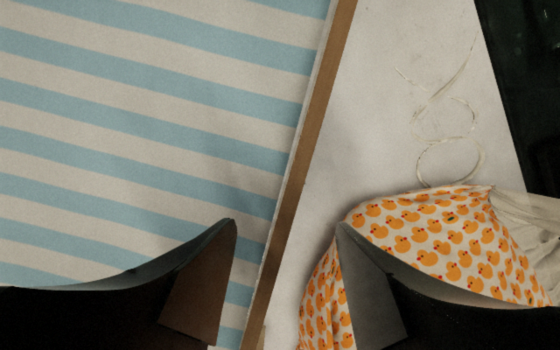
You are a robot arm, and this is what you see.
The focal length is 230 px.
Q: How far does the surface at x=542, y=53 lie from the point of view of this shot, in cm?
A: The camera is 26.1 centimetres from the surface at x=542, y=53.
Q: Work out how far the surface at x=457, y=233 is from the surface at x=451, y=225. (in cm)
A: They're about 1.0 centimetres apart.
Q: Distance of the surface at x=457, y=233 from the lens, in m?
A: Close to 0.243 metres.
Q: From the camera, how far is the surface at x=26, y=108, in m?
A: About 0.199 metres.
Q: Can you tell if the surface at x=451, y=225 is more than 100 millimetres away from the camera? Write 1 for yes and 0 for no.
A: 1
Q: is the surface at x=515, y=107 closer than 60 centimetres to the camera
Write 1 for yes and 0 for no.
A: 1
